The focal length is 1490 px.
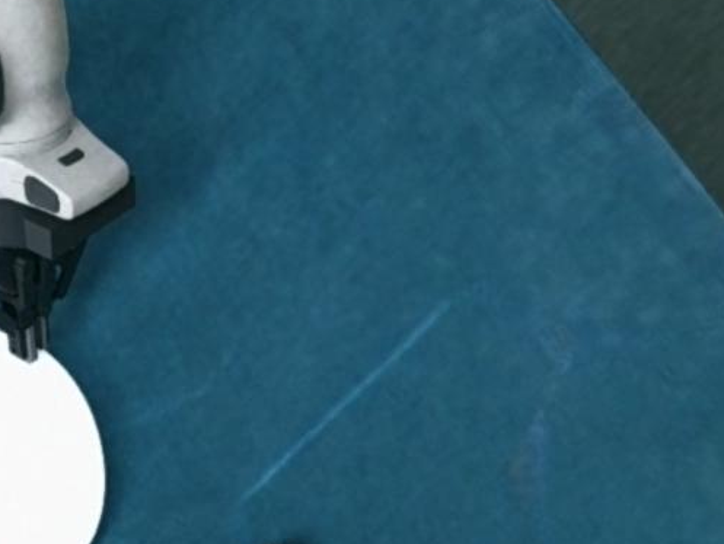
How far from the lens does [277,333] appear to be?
114.4cm

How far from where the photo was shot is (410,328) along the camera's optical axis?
109.5 cm

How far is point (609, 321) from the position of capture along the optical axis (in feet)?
3.379

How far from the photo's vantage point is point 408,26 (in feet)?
3.628

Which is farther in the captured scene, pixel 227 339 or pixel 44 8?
pixel 227 339

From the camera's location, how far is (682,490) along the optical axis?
100.4cm

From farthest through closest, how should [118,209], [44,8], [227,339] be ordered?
[227,339] → [118,209] → [44,8]

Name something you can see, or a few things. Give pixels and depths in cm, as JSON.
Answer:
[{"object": "white plate", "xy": [9, 499], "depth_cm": 124.3}]

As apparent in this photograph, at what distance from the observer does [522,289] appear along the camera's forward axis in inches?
41.67

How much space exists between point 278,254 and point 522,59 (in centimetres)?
24.0

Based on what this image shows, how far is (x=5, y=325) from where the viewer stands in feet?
3.680

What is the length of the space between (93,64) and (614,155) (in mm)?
455

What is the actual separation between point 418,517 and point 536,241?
0.706 feet

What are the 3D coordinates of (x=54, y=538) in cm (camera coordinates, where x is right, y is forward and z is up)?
(-25.1, 121.9, -21.7)

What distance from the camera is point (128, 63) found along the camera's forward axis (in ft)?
3.995

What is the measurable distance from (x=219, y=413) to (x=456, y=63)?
12.89 inches

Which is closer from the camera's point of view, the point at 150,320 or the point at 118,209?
the point at 118,209

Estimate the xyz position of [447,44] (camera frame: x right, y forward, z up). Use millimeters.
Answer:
(63, 1091, 167)
